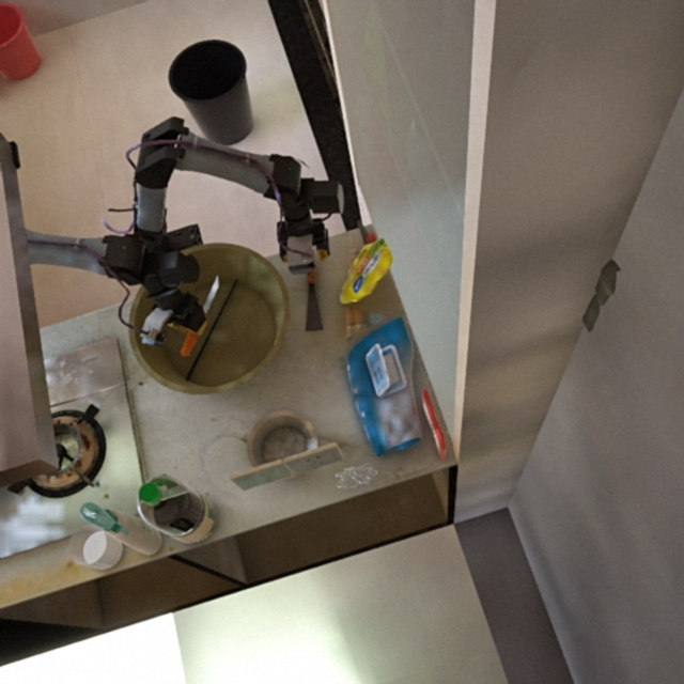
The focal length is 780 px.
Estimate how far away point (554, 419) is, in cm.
137.8
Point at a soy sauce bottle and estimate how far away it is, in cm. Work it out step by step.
Pixel: (197, 513)
Endpoints: (163, 533), (189, 486)
Size in pixels = √((189 - 163)² + (533 - 486)²) = 54 px
Real size ≈ 9.6 cm
Distance = focal length × real size / size in pixels = 780 × 9.6 / 54 = 138.7 cm
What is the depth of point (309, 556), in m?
2.194
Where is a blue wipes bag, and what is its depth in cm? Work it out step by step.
Pixel: (383, 402)
Endpoints: (353, 396), (411, 380)
Size in pixels = √((411 - 353)² + (396 - 380)²) = 60 px
Real size ≈ 12.7 cm
Distance = focal length × real size / size in pixels = 780 × 12.7 / 60 = 165.1 cm
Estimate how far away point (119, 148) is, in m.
2.915
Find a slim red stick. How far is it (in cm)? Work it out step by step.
Pixel: (436, 429)
Endpoints: (423, 390), (445, 457)
Size in pixels = √((445 - 423)² + (457 - 390)²) = 71 px
Real size ≈ 14.0 cm
Distance = focal length × real size / size in pixels = 780 × 14.0 / 71 = 153.8 cm
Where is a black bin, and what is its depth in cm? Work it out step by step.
Pixel: (219, 115)
Endpoints: (189, 46), (249, 132)
Size in pixels = √((249 - 189)² + (132 - 46)²) = 105 px
Real size ≈ 35.4 cm
Distance = focal length × real size / size in pixels = 780 × 35.4 / 105 = 263.0 cm
